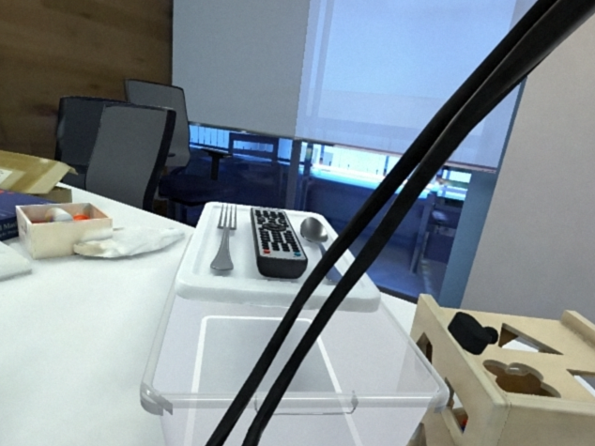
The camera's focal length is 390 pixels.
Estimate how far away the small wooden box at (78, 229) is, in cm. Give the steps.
Physical size ≈ 16.5 cm
Edges: (18, 233), (112, 227)
Size in pixels = √((112 − 18)² + (233 − 227)²) = 94 px
Distance = focal length × physical size ÷ size in pixels = 390 × 16.5 ÷ 94 = 68.5 cm
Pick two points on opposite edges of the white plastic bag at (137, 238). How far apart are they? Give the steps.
Physical size ≈ 22.8 cm
Edges: (73, 247), (184, 233)
Size in pixels = √((184 − 73)² + (247 − 233)²) = 112 px
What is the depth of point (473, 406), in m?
0.23
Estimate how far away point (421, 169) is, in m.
0.11
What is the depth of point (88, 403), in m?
0.36
